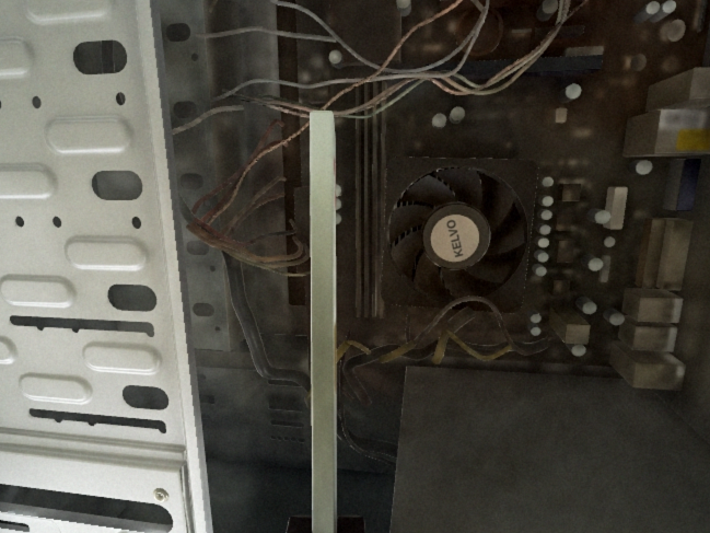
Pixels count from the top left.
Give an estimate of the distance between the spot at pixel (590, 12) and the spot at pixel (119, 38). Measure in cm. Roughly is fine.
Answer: Approx. 23 centimeters
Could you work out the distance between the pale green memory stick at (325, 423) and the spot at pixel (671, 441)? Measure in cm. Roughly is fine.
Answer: Approx. 19 centimeters
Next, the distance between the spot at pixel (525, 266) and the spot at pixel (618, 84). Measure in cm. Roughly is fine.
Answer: Approx. 11 centimeters
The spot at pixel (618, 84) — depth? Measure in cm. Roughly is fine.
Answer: Approx. 24 centimeters
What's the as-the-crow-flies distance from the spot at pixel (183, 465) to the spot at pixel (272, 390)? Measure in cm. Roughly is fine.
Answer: Approx. 16 centimeters
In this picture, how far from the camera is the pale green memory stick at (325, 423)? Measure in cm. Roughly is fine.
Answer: Approx. 11 centimeters
